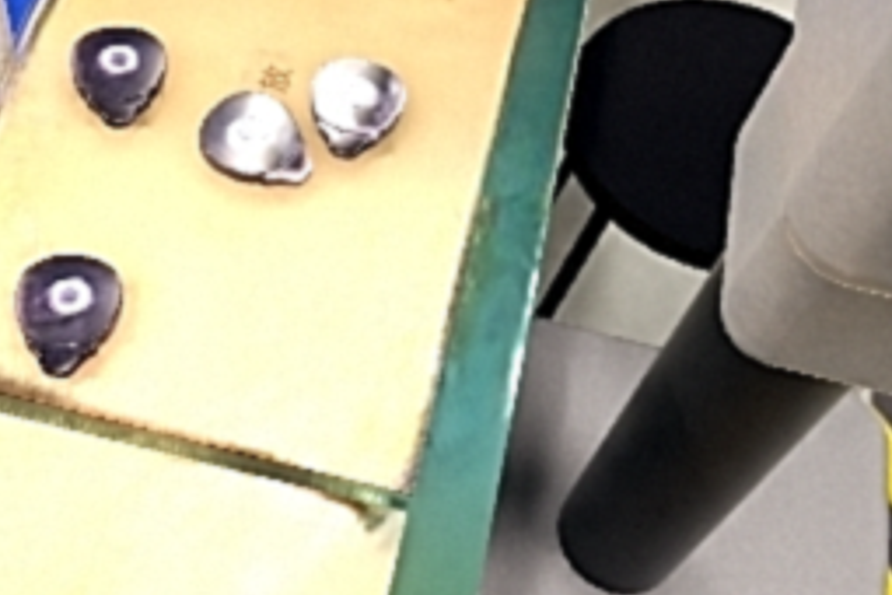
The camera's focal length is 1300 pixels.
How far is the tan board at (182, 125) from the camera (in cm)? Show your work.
Actual size ≈ 35.3 cm
Edges: (13, 83), (480, 199)
Size in the image = √((480 − 13)² + (199 − 83)²) = 481 px
Depth = focal length × actual size / size in the image = 1300 × 35.3 / 481 = 95.4 cm
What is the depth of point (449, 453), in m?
0.842
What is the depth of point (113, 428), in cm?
82.8
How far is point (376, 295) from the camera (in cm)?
89.2
